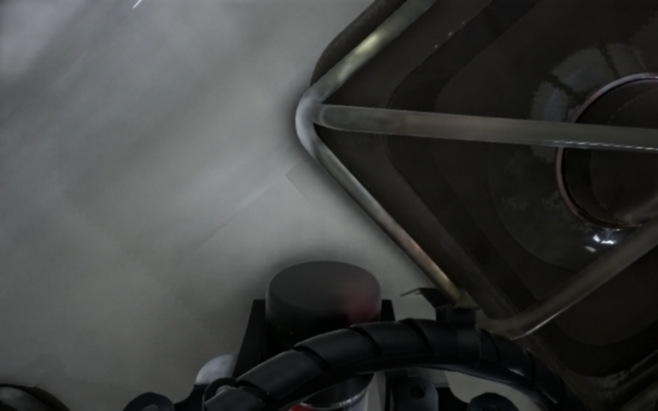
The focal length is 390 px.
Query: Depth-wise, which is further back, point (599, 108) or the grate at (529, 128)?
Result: Point (599, 108) lies farther out.
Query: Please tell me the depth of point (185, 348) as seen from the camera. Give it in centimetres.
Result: I'd say 17.5 cm.
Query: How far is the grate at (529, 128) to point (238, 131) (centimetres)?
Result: About 10.1 cm, straight-line.
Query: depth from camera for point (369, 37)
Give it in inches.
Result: I'd say 5.4 in.
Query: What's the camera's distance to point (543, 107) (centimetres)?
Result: 17.0 cm or so.
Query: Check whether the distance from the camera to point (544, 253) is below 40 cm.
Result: Yes
